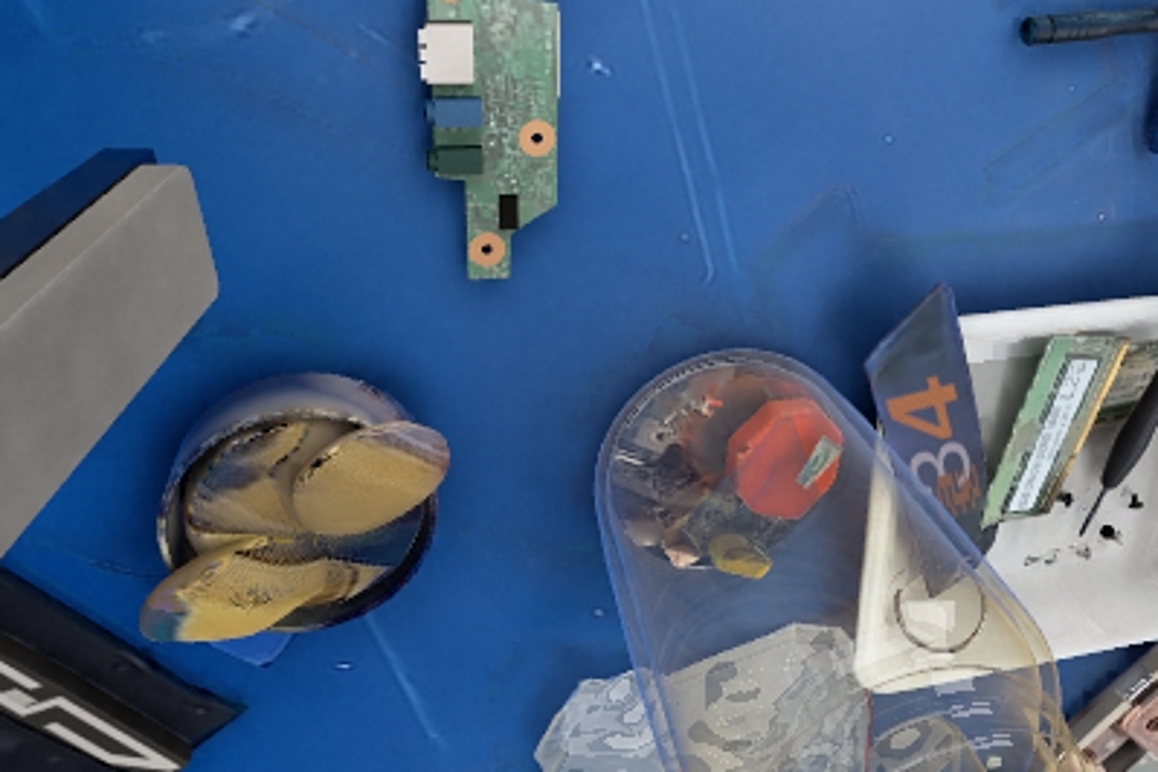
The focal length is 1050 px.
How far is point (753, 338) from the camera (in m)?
0.282
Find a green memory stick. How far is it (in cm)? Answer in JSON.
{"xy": [1028, 468], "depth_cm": 31.7}
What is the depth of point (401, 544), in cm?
25.3
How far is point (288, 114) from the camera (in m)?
0.225
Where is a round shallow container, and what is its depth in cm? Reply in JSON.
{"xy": [280, 544], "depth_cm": 24.1}
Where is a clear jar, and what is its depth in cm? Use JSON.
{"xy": [764, 613], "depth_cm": 19.0}
